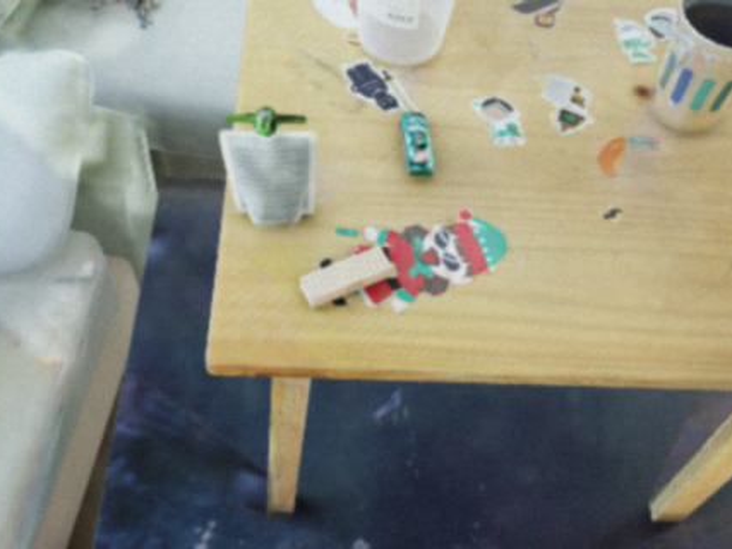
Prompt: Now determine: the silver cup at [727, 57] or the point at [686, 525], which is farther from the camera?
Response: the point at [686, 525]

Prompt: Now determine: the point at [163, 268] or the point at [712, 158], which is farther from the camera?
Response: the point at [163, 268]

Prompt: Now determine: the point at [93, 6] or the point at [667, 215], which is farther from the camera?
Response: the point at [93, 6]

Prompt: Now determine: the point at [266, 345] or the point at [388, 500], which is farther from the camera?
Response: the point at [388, 500]

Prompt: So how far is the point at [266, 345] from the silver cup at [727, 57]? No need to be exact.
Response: 18in

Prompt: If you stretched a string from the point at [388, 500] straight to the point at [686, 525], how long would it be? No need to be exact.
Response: 16in

